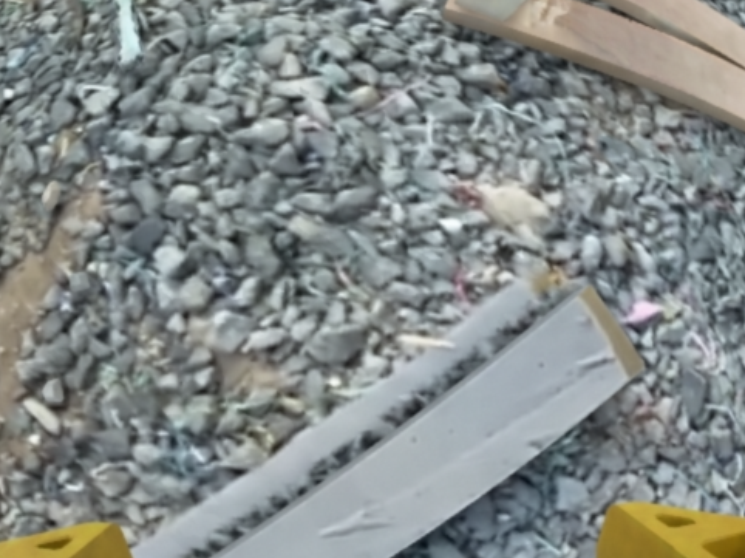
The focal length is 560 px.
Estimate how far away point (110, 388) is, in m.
0.366
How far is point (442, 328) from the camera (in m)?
0.361
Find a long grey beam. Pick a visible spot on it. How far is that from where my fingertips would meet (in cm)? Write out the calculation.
Where the fingertips would meet: pixel (361, 548), depth ≈ 9.1 cm
Long grey beam: pixel (504, 416), depth ≈ 31.8 cm
Ahead = object depth - fingertip depth = 31.8 - 9.1 = 22.7 cm
Right of the fingertips ≈ 9.3 cm
Down from the fingertips ≈ 1.1 cm
Straight-line distance = √(ahead² + right² + down²) = √(22.7² + 9.3² + 1.1²) = 24.6 cm
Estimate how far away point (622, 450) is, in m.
0.346
